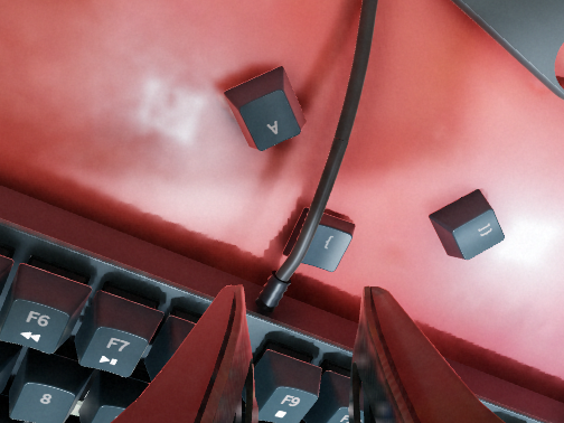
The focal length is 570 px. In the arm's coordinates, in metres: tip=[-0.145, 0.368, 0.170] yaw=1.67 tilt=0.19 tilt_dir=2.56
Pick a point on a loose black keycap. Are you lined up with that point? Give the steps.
Loose black keycap: at (265, 124)
Spot straight below the gripper: (262, 154)
Gap right in the picture ≈ 0.000 m
Gap up in the picture ≈ 0.011 m
Picture right, in the arm's axes = (cos(yaw), sin(yaw)) = (cos(1.67), sin(1.67)) = (-0.099, 0.995)
Picture up, in the arm's axes = (-sin(yaw), cos(yaw)) = (-0.995, -0.099)
Move = gap right · picture right + gap up · picture up = 0.000 · (-0.099, 0.995) + 0.011 · (-0.995, -0.099) = (-0.011, -0.001) m
New position = tip + move = (-0.145, 0.368) + (-0.011, -0.001) = (-0.156, 0.367) m
Distance to move = √((-0.011)² + (-0.001)²) = 0.011 m
Lined up (within 0.02 m)? 0.011 < 0.02, so yes
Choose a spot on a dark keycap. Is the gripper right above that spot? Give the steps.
Dark keycap: at (459, 224)
Spot straight below the gripper: (262, 154)
Gap right in the picture ≈ 0.058 m
Gap up in the picture ≈ -0.023 m
Picture right, in the arm's axes = (cos(yaw), sin(yaw)) = (cos(1.67), sin(1.67)) = (-0.099, 0.995)
Picture up, in the arm's axes = (-sin(yaw), cos(yaw)) = (-0.995, -0.099)
Move = gap right · picture right + gap up · picture up = 0.058 · (-0.099, 0.995) + (-0.023) · (-0.995, -0.099) = (0.017, 0.060) m
New position = tip + move = (-0.145, 0.368) + (0.017, 0.060) = (-0.128, 0.428) m
Distance to move = √(0.017² + 0.060²) = 0.062 m
Lined up (within 0.02 m)? 0.062 ≥ 0.02, so no
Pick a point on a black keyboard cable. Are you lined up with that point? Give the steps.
Black keyboard cable: at (329, 175)
Spot straight below the gripper: (262, 154)
Gap right in the picture ≈ 0.016 m
Gap up in the picture ≈ -0.001 m
Picture right, in the arm's axes = (cos(yaw), sin(yaw)) = (cos(1.67), sin(1.67)) = (-0.099, 0.995)
Picture up, in the arm's axes = (-sin(yaw), cos(yaw)) = (-0.995, -0.099)
Move = gap right · picture right + gap up · picture up = 0.016 · (-0.099, 0.995) + (-0.001) · (-0.995, -0.099) = (-0.001, 0.016) m
New position = tip + move = (-0.145, 0.368) + (-0.001, 0.016) = (-0.146, 0.384) m
Distance to move = √((-0.001)² + 0.016²) = 0.016 m
Lined up (within 0.02 m)? 0.016 < 0.02, so yes
